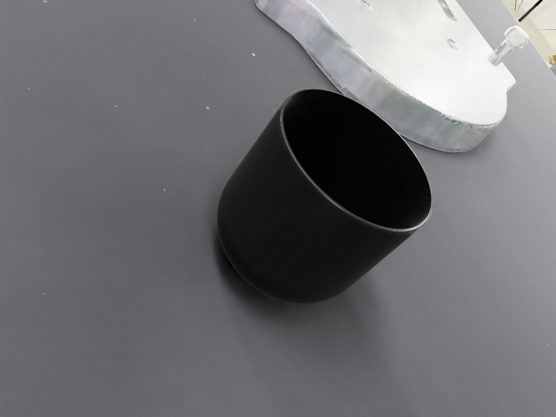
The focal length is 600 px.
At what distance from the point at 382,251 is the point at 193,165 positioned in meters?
0.081

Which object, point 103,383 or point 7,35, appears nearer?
point 103,383

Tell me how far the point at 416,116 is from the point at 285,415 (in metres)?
0.180

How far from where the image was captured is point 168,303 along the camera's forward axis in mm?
172

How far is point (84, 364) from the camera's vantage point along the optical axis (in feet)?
0.486

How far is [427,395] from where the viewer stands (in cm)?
20.4

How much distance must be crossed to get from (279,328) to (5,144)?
0.099m

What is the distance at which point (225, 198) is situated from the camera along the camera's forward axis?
7.08 inches

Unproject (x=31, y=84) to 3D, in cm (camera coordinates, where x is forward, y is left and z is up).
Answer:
(19.6, 8.1, 4.0)

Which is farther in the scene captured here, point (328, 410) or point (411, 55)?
point (411, 55)

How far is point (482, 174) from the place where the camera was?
33.0cm

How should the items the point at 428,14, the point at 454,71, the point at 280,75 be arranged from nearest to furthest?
the point at 280,75, the point at 454,71, the point at 428,14

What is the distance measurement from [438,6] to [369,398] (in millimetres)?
298

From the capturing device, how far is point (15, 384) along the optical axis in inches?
5.39

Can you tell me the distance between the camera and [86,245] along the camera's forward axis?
0.169 m

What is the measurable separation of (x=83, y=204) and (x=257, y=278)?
0.184 feet

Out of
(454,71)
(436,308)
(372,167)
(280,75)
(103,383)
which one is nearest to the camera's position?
(103,383)

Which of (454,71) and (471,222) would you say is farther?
(454,71)

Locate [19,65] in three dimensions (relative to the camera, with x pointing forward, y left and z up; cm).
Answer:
(19.8, 8.6, 4.7)

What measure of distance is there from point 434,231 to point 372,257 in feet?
0.368

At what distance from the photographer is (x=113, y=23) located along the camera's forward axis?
9.39 inches

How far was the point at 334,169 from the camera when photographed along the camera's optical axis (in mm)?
205

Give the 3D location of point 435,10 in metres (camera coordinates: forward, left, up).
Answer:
(0.393, -0.103, 0.130)
